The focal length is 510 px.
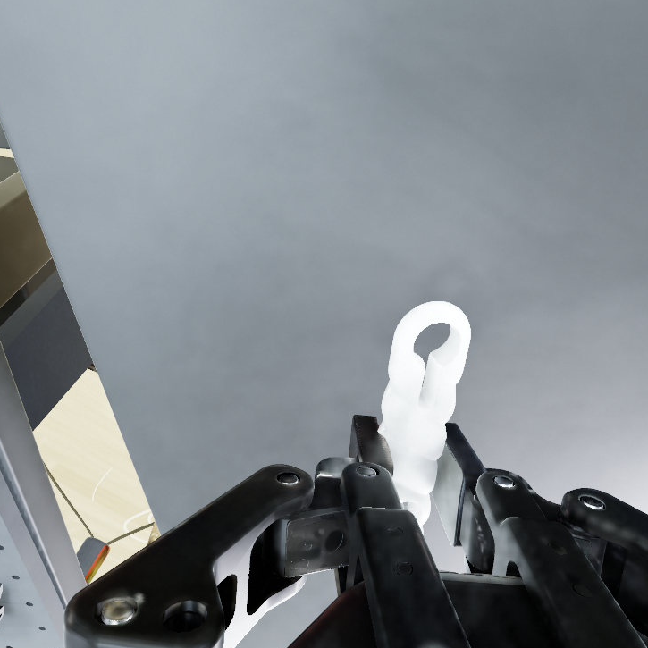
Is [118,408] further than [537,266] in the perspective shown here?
Yes

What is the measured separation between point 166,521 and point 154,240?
17.2 centimetres

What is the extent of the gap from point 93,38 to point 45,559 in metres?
0.302

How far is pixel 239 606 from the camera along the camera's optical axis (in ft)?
0.326

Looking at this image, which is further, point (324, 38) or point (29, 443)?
point (29, 443)

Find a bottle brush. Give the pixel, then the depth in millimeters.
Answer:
(408, 431), 144 millimeters

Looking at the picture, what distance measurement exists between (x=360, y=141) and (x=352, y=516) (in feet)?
0.386

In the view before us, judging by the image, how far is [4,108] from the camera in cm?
16.1

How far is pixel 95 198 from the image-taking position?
0.582 ft

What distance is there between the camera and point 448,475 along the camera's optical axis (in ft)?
0.474

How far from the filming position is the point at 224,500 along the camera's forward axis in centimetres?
10.5

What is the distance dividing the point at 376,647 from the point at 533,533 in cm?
3.9

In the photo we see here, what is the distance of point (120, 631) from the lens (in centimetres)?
7.1

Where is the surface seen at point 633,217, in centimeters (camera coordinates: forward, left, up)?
(18.1, -11.0, 3.8)

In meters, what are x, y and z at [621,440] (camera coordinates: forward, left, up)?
(0.243, -0.143, -0.056)

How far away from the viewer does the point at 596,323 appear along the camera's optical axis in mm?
206

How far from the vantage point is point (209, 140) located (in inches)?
6.55

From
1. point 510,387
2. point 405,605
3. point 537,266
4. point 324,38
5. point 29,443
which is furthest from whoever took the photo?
point 29,443
